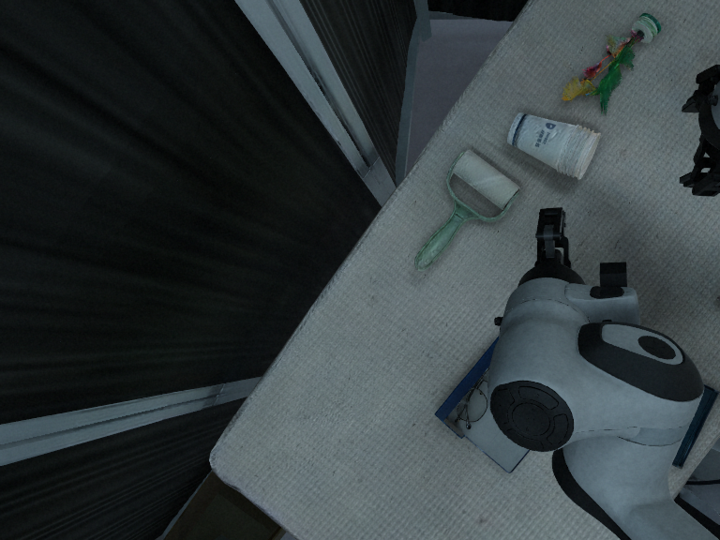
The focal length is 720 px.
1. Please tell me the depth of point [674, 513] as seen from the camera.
Around 625 millimeters.
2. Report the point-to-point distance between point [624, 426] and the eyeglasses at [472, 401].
Somewhere around 496 millimeters.
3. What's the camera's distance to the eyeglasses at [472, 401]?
Close to 1087 millimeters.
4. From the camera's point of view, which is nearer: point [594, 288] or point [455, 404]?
That's point [594, 288].
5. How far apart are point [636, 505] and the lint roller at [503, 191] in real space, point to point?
564 millimeters or so.
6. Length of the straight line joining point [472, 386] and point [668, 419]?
Roughly 515 millimeters.
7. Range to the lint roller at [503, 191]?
1092 millimeters or so.
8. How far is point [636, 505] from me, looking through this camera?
I'd estimate 632 millimeters.
